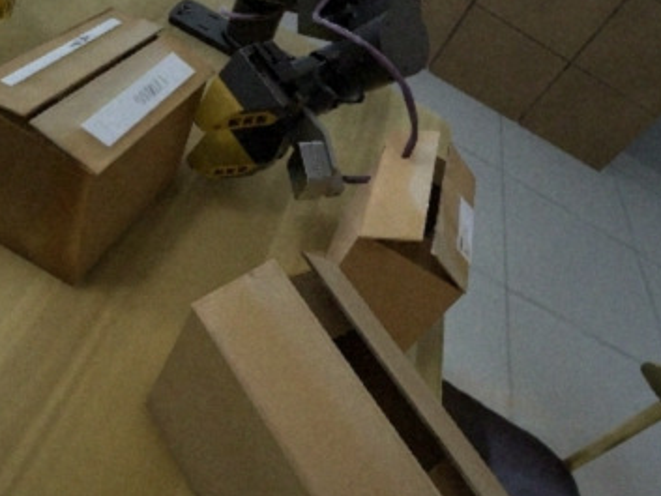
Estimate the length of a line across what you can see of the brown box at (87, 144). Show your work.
Real size ≈ 15.7 cm
Edge pixels: (0, 64), (149, 202)
Size in pixels = √((149 - 0)² + (202 - 64)²) = 203 px
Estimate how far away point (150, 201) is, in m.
0.493
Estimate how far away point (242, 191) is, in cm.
55.7
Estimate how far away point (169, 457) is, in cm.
36.7
